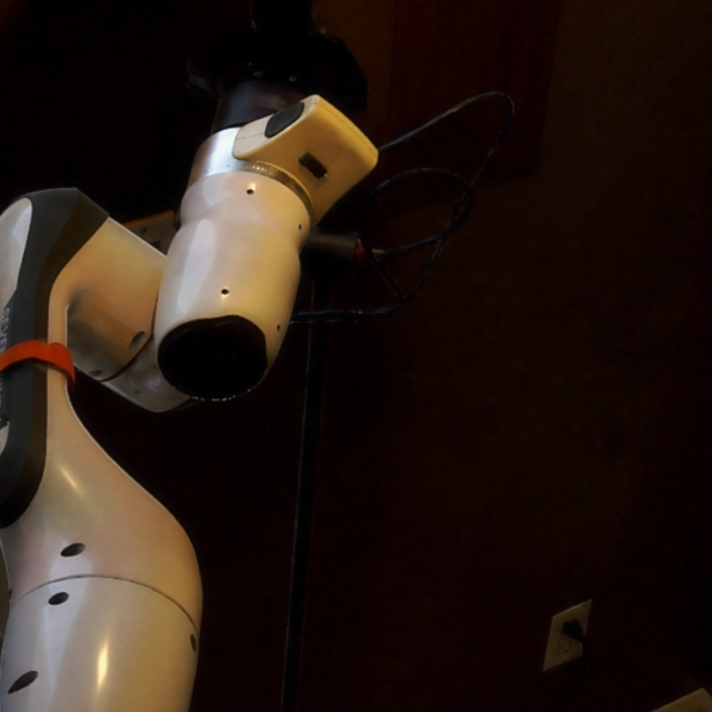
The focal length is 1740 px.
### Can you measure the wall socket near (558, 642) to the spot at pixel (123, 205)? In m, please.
1.14 metres.

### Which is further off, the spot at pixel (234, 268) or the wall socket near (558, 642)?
The wall socket near (558, 642).

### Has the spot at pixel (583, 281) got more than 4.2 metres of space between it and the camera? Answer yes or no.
No.

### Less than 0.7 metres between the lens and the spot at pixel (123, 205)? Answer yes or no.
No.

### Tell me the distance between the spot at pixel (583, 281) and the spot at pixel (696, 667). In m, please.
0.93 metres.

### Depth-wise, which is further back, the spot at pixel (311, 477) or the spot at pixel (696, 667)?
The spot at pixel (696, 667).

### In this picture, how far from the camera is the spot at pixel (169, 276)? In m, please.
1.09 metres.

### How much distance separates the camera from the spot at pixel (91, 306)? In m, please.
1.11 metres.

